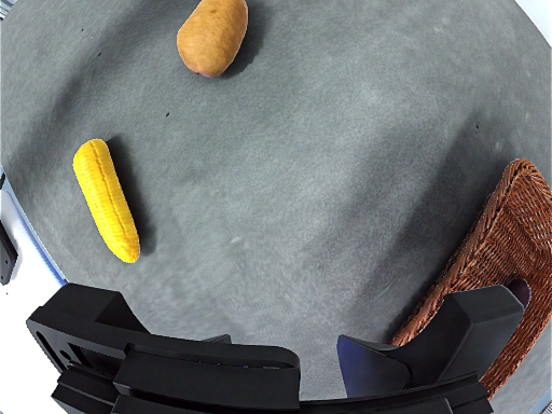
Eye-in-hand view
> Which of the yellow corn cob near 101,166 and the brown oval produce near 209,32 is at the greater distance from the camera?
yellow corn cob
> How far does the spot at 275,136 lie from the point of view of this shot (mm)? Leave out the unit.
242
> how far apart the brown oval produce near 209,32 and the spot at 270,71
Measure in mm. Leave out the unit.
73
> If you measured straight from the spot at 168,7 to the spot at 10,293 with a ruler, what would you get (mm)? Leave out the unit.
496
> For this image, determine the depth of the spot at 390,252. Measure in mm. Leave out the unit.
246
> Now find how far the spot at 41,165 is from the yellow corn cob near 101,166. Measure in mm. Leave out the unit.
149
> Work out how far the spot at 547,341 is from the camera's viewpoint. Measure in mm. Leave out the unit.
243
